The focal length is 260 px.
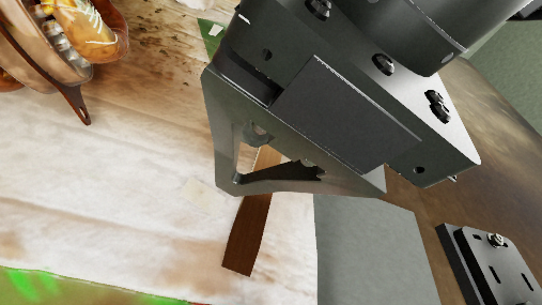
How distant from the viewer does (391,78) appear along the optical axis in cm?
5.9

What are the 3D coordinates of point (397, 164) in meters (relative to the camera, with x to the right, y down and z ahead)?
(0.030, 0.003, 0.064)

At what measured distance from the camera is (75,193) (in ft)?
0.500

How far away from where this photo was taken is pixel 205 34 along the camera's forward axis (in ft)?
1.075

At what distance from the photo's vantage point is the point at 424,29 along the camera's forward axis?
64 millimetres

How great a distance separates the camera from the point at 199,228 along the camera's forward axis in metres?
0.168

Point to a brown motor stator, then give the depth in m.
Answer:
(48, 24), 0.141 m

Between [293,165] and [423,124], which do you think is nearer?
[423,124]

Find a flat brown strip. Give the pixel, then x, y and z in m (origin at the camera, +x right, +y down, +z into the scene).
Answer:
(249,219), at (-0.016, 0.049, 0.184)

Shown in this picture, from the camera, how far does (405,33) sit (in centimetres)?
6.5

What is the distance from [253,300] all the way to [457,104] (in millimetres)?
1783

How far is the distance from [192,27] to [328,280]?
0.520 metres

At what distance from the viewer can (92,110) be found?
19.5cm

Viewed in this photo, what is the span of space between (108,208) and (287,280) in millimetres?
124

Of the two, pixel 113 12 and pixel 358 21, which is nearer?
pixel 358 21

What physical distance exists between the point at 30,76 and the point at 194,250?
5.62 inches

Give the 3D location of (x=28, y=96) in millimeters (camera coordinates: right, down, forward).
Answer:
(-181, -41, 181)

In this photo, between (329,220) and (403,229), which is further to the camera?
(403,229)

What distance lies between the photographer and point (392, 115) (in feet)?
0.181
